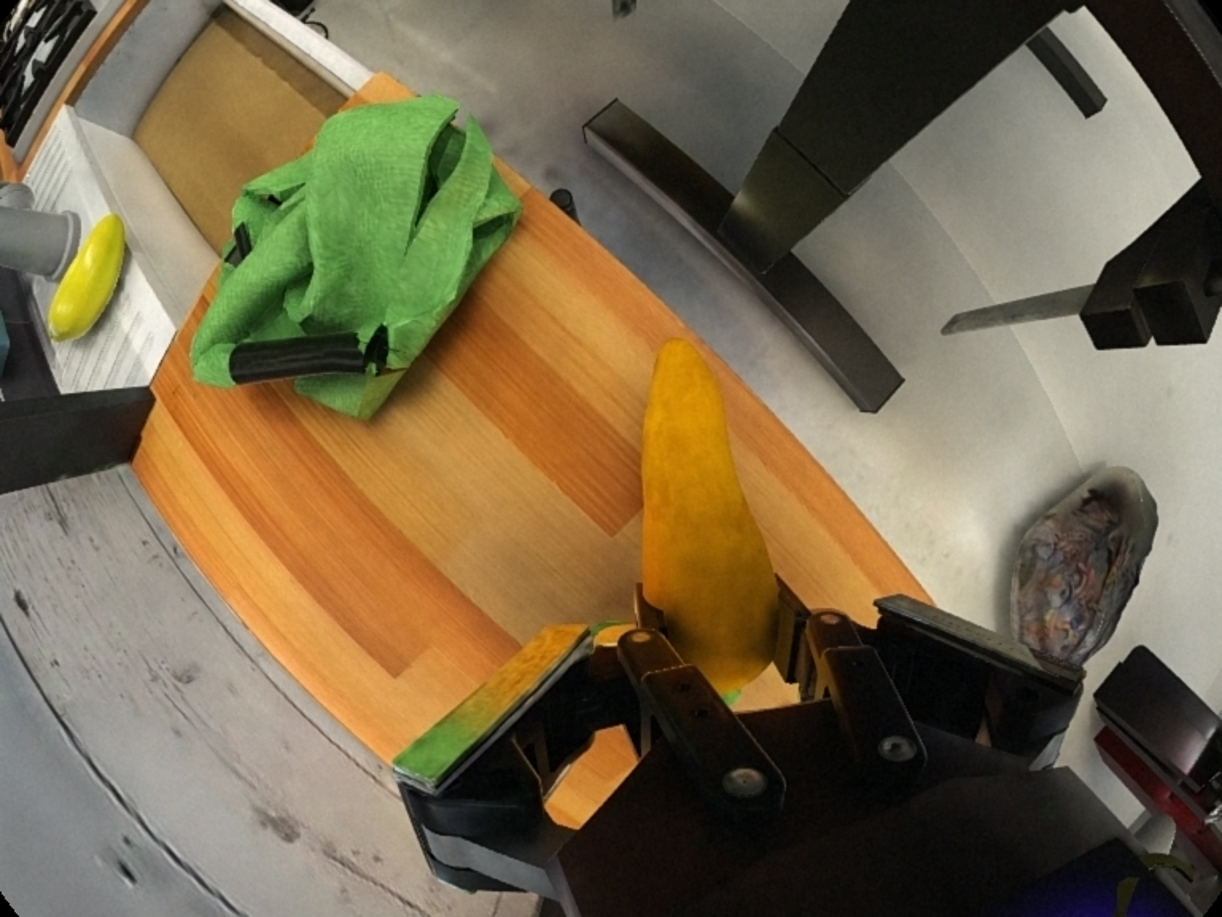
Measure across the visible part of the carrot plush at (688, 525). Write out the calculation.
Real size: about 3.1 cm
Edge pixels: (643, 539), (749, 508)
Size in the image = sqrt((749 - 643)^2 + (539 - 508)^2) = 110 px
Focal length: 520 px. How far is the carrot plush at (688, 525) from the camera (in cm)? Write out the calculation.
Depth = focal length * real size / size in the image = 520 * 3.1 / 110 = 14.7 cm
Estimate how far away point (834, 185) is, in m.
0.37
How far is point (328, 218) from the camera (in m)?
0.14
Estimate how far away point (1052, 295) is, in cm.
15.7
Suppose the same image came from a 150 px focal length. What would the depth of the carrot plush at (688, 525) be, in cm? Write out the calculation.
Depth = focal length * real size / size in the image = 150 * 3.1 / 110 = 4.2 cm
